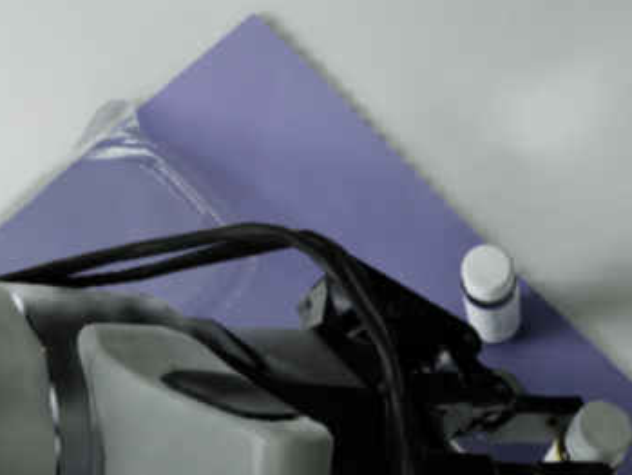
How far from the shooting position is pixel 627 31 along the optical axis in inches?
26.65

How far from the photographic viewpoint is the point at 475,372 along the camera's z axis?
1.504 ft

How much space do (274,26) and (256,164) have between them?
79mm

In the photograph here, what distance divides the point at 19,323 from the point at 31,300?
13 millimetres

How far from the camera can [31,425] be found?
30.2 cm

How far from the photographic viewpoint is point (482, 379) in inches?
17.67

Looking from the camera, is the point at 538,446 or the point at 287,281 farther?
the point at 287,281

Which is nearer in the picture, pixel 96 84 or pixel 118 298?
pixel 118 298

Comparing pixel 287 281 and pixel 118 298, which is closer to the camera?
pixel 118 298

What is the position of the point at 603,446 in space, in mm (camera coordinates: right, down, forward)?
(98, 71, 461)

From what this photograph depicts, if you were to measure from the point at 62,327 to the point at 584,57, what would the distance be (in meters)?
0.417

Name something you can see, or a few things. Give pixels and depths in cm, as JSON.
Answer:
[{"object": "vial", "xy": [491, 330], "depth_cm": 60.4}]

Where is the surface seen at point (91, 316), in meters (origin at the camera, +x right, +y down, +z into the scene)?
(-0.054, 0.019, 0.333)

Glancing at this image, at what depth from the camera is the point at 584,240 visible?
0.643 metres

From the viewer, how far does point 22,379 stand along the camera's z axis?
30.6 centimetres

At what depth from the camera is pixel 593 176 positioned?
653 millimetres

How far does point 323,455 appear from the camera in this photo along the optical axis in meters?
0.293

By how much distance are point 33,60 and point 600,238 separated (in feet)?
1.017
